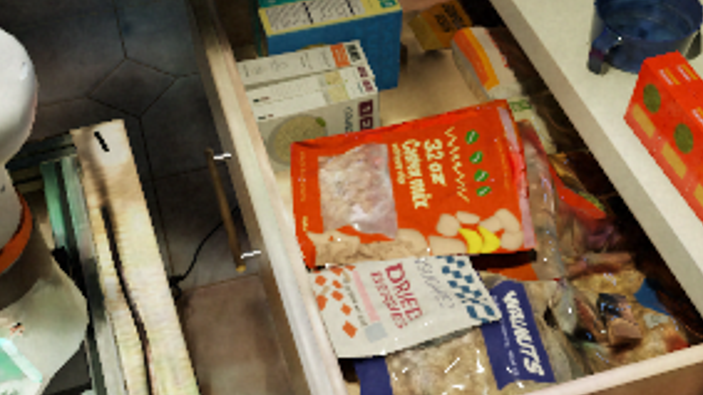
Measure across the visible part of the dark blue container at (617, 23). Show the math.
Actual size ≈ 11.2 cm
Opposite edges: (591, 24), (700, 24)
Size in pixels = 700 - 591 = 109 px
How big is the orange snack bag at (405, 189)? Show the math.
Actual size ≈ 26.2 cm
Opposite edges: (293, 204), (526, 173)
Size in pixels = √((526 - 293)² + (204 - 173)²) = 235 px
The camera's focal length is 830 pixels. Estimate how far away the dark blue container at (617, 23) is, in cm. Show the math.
Distance = focal length × actual size / size in pixels = 830 × 11.2 / 109 = 85.3 cm
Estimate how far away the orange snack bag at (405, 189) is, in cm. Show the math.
Distance = focal length × actual size / size in pixels = 830 × 26.2 / 235 = 92.5 cm
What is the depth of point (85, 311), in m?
0.821
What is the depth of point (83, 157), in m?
1.024
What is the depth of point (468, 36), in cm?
112.2
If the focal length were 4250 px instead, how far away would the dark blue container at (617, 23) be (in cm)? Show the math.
Distance = focal length × actual size / size in pixels = 4250 × 11.2 / 109 = 436.7 cm
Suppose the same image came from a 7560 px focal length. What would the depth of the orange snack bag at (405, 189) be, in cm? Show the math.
Distance = focal length × actual size / size in pixels = 7560 × 26.2 / 235 = 842.9 cm
